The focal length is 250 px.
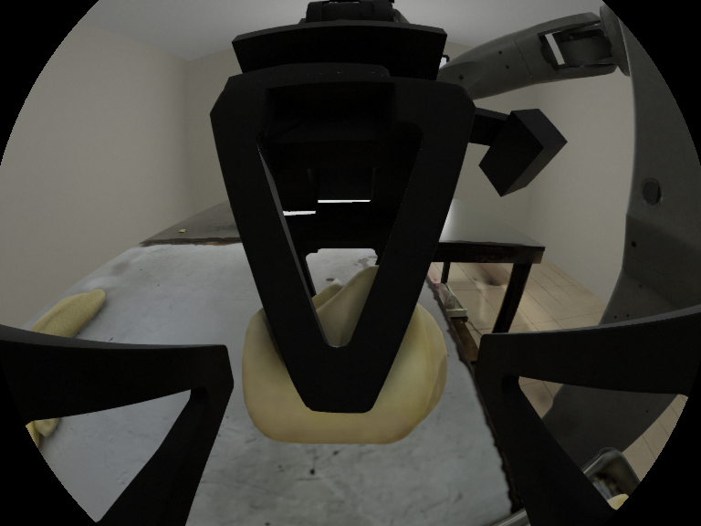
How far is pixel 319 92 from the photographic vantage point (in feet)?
0.16

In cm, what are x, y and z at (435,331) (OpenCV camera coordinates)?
(2.5, 2.0, 7.0)

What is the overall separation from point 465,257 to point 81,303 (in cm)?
108.9

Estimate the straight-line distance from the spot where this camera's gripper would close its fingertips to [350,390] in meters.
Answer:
0.02

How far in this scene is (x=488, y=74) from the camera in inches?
12.77

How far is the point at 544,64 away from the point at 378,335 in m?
0.52

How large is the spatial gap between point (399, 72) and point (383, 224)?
0.07 m

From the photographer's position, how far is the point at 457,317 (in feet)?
4.65

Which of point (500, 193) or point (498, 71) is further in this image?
point (498, 71)

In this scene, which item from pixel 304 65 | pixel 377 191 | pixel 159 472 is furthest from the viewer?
pixel 377 191

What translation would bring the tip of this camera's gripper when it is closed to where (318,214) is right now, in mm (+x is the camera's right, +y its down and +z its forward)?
(-16, -52, 51)

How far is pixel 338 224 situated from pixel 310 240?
1.5cm

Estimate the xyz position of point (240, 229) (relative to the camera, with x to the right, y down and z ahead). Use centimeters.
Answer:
(-2.3, -0.7, 4.9)

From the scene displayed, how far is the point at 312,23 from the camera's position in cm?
5.0

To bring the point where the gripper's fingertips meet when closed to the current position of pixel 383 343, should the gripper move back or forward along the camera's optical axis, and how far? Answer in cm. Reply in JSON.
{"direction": "back", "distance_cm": 1.7}

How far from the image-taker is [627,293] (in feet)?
0.61

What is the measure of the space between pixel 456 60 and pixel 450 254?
1.896 ft

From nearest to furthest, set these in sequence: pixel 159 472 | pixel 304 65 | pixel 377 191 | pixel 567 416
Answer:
1. pixel 159 472
2. pixel 304 65
3. pixel 377 191
4. pixel 567 416

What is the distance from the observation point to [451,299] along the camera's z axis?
1533 mm

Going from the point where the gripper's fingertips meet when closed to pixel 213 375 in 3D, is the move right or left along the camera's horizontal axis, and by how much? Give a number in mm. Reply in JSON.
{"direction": "left", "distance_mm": 36}

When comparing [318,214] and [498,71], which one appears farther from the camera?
[498,71]

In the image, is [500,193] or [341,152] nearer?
[341,152]

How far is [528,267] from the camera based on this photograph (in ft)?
2.62

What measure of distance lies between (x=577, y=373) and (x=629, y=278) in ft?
1.21

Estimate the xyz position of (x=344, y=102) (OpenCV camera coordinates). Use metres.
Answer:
(-0.001, -0.039, 0.052)

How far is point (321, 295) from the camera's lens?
0.08 meters

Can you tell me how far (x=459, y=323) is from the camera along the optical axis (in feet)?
4.51
